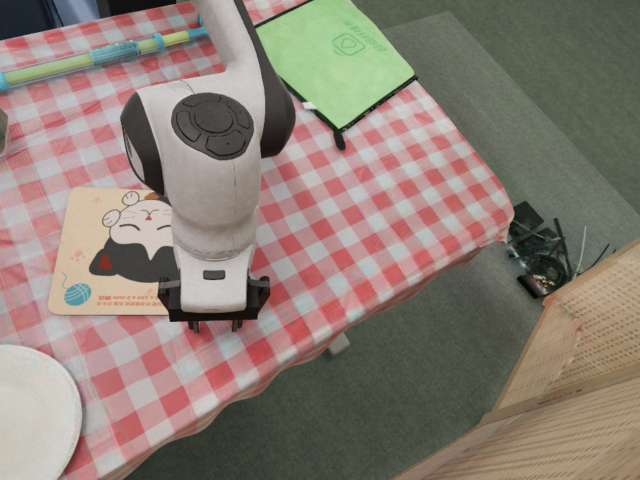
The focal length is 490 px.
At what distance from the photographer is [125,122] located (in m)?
0.475

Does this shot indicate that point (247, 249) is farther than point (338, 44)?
No

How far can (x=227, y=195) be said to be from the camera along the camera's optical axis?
1.422 ft

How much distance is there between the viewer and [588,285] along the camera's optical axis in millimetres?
1407

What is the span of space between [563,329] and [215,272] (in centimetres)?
117.8

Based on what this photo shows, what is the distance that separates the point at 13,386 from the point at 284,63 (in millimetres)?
691

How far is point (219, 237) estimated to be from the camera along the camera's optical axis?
0.478m

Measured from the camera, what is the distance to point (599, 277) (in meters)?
1.369

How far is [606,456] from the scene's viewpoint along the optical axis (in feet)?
1.702

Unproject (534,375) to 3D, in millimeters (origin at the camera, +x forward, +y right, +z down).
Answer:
(1316, 575, 364)

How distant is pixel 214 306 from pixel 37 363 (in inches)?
11.46

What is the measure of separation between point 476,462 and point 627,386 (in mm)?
286

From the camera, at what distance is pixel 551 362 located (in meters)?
1.271

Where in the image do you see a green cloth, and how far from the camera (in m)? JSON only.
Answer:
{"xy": [322, 65], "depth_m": 0.964}

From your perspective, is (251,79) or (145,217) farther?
(145,217)

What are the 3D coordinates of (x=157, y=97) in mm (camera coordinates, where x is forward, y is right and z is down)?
(467, -152, -133)

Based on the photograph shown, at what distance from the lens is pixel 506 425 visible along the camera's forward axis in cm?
112.7

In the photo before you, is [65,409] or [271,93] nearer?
[271,93]
